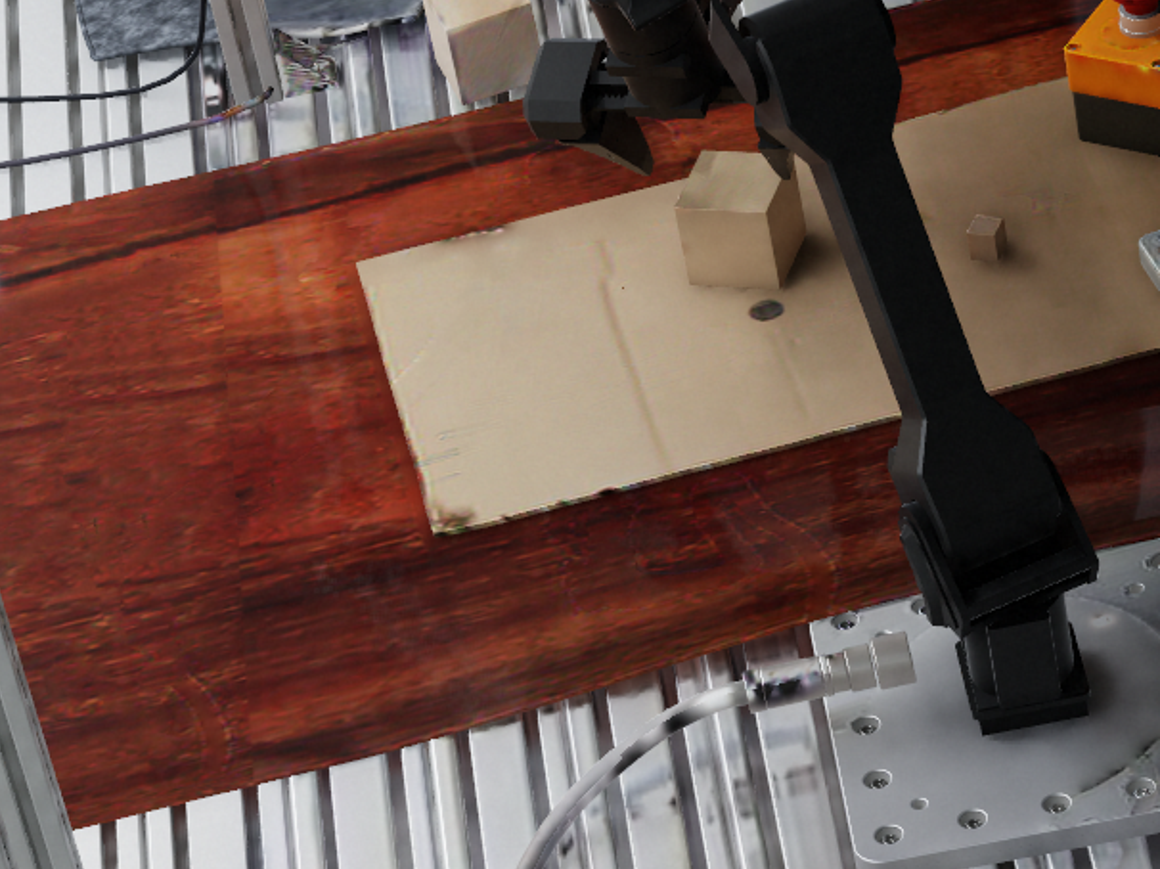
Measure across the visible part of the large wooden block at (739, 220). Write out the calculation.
Actual size ≈ 8.4 cm
Endpoints: (739, 151), (739, 287)
Apparent size = 287 - 151 = 136 px
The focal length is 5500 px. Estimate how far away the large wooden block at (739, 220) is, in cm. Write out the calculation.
Depth = focal length * actual size / apparent size = 5500 * 8.4 / 136 = 339.7 cm
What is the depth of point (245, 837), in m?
3.056
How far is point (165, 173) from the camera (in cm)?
359.0
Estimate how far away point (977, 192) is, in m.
3.397
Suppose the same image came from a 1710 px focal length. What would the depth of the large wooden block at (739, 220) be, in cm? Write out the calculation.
Depth = focal length * actual size / apparent size = 1710 * 8.4 / 136 = 105.6 cm
